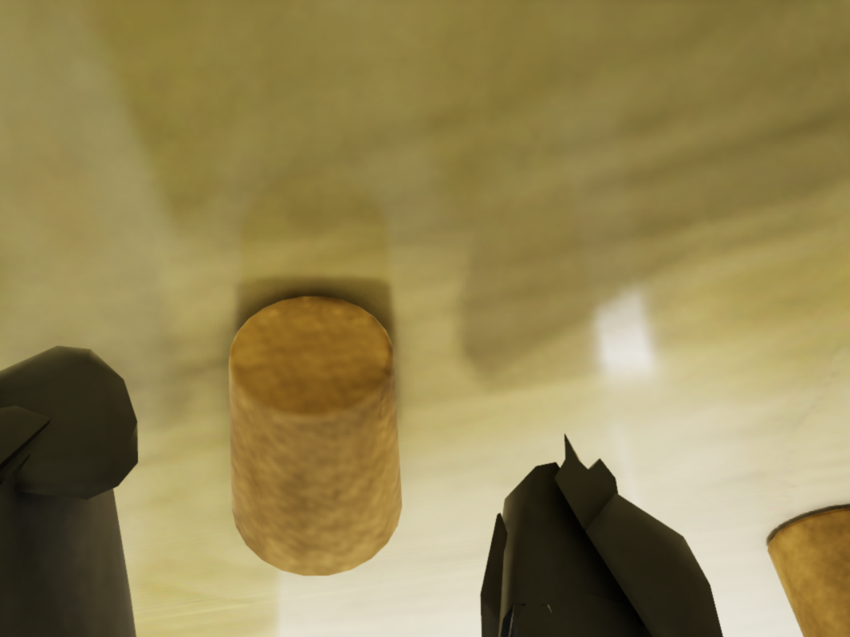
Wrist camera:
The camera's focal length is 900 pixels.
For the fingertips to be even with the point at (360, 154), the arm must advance 0.5 in.
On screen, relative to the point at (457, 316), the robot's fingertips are lower.
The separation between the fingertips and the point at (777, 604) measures 5.2 in.
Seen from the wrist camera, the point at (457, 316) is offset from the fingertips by 0.6 in right.
